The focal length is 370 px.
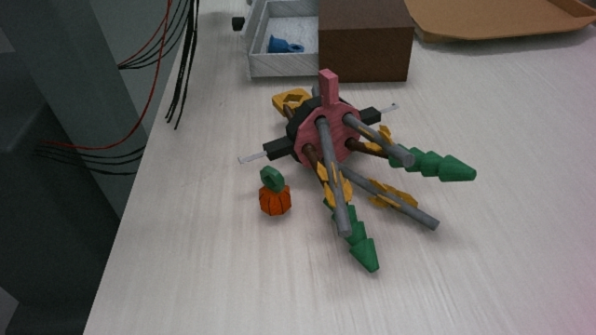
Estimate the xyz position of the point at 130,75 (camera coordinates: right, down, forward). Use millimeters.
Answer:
(-958, -526, 2121)

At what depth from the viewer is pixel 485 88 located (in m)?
0.502

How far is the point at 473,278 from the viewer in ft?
0.994

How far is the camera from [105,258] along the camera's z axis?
0.884 metres

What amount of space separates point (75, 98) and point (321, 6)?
506mm

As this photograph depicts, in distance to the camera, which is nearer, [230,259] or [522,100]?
[230,259]

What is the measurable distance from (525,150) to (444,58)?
22.0 cm

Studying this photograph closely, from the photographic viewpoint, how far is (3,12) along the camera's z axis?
59.9cm

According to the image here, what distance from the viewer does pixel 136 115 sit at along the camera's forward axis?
872mm

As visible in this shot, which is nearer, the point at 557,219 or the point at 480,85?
the point at 557,219

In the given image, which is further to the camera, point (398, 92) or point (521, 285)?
point (398, 92)

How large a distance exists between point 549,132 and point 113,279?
1.592ft

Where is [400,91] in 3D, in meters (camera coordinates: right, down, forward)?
(0.142, -0.104, 0.509)

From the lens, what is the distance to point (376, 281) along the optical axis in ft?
1.004

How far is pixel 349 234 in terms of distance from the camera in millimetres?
274

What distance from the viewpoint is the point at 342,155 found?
401mm

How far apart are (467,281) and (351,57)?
32.3 cm
